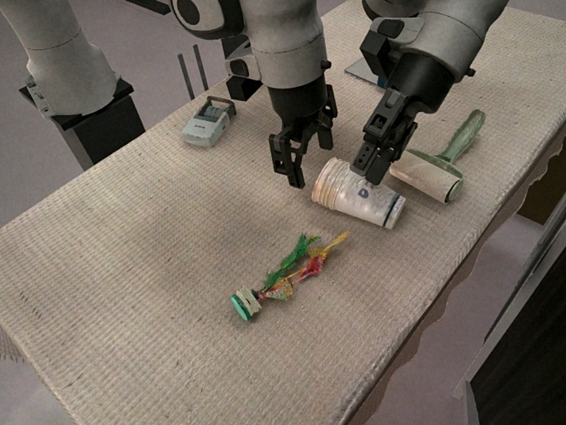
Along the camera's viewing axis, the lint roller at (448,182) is 63.7 centimeters out.
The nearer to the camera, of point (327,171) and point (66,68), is point (327,171).
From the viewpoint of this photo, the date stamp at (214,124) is 79.8 centimeters away.
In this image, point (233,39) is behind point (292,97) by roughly 63.6 centimeters.
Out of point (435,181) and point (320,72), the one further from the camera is point (435,181).
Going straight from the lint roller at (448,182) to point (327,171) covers 17.9 centimeters.
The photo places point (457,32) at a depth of 50.1 centimeters.
